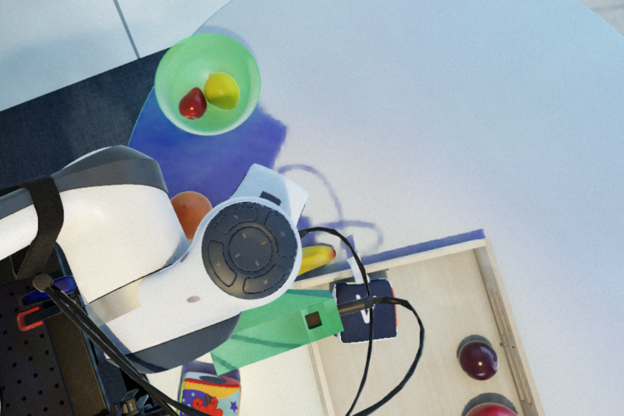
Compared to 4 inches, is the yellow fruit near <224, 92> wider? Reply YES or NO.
NO

